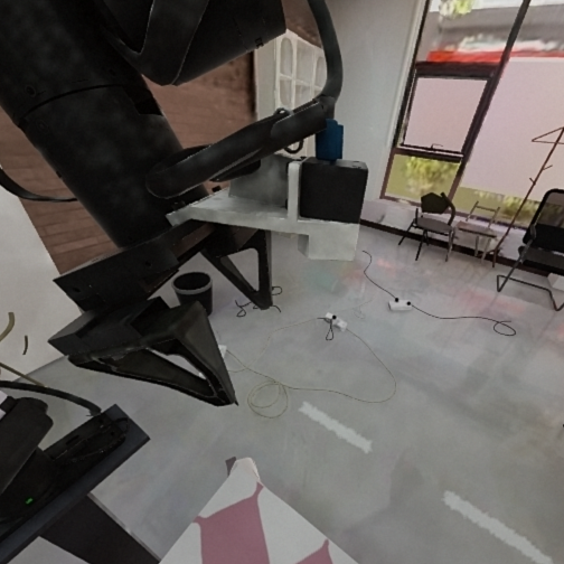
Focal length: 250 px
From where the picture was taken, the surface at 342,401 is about 1260 mm away.
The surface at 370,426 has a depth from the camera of 1135 mm.
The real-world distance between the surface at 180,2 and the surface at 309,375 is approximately 1490 mm.
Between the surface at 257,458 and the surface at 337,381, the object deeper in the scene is the surface at 337,381.
